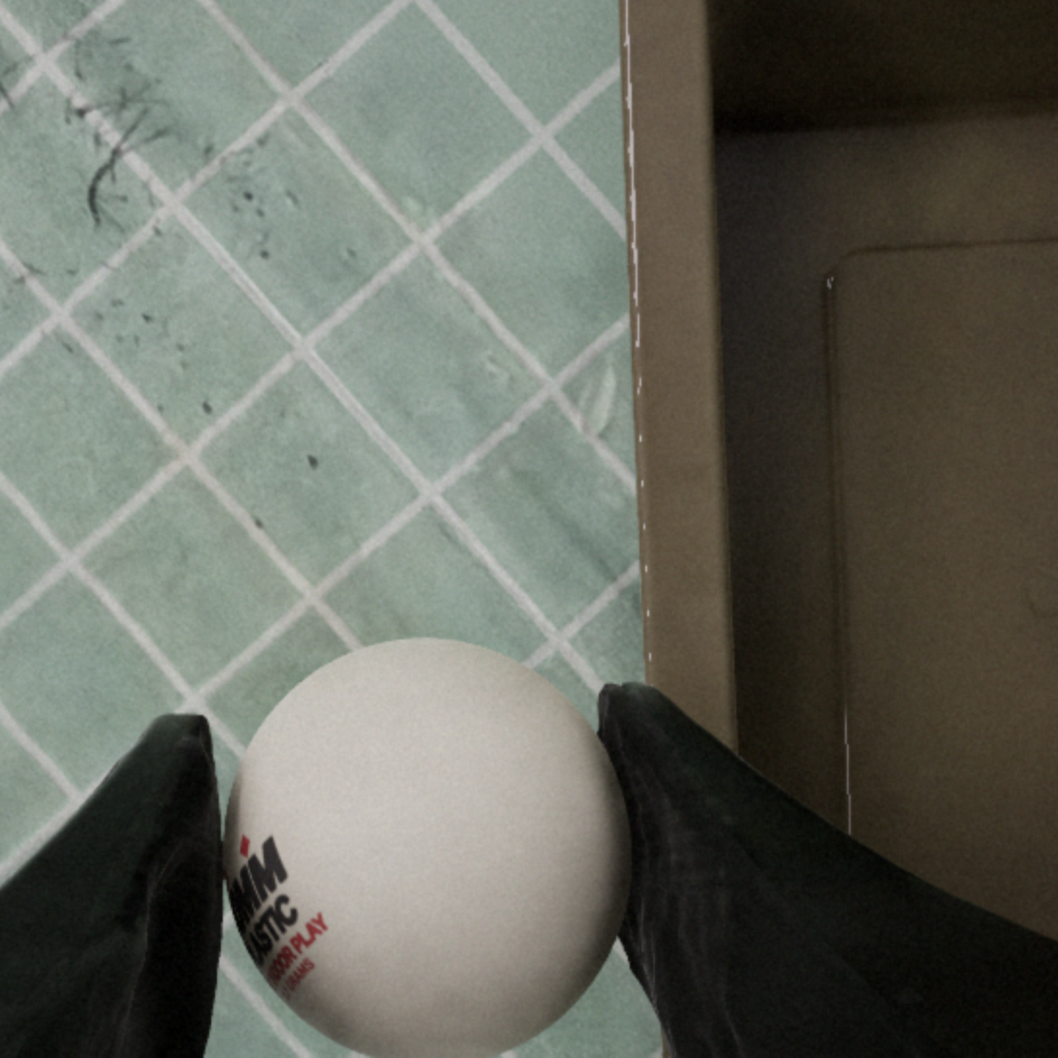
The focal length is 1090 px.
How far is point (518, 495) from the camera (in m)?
0.270
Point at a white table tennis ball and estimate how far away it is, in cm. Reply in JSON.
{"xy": [473, 816], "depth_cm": 9.1}
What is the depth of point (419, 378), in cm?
27.0
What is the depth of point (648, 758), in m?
0.096
